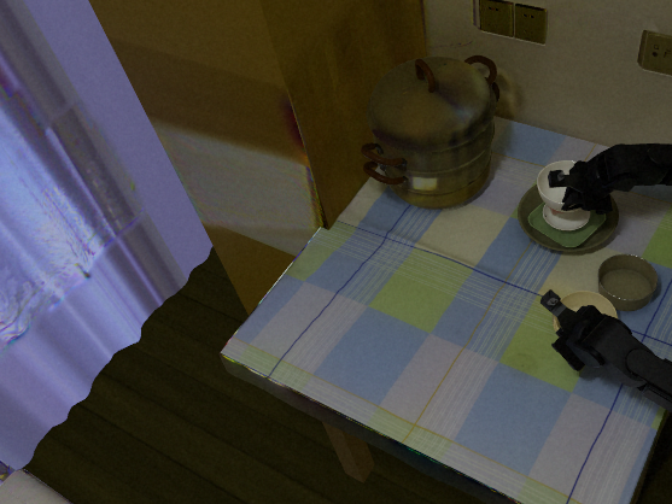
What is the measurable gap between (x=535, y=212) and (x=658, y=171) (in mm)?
342

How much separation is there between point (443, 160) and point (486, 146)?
116mm

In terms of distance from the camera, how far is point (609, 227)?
59.80 inches

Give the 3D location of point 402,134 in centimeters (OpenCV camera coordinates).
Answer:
(14.4, -24.1, 147.9)

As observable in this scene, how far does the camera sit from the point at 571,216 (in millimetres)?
1567

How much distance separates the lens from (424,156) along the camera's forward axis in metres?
1.494

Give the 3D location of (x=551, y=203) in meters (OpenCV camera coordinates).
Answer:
(0.449, -0.101, 1.469)

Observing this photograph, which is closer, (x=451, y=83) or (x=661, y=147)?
(x=661, y=147)

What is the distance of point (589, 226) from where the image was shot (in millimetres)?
1549

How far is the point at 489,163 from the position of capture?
5.309ft

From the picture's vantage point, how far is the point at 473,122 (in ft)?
4.815

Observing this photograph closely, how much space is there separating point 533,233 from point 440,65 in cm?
41.2

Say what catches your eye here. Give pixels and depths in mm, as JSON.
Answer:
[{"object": "cookware", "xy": [399, 118], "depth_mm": 1481}, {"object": "small olive-grey bowl", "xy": [637, 279], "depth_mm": 1450}, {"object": "steamer pot", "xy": [446, 185], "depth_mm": 1569}, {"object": "large shallow dish", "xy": [526, 201], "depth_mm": 1598}]

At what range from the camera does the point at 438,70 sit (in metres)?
1.533

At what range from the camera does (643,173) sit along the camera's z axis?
1283 millimetres

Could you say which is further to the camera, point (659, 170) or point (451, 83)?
point (451, 83)

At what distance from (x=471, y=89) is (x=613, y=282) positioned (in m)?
0.488
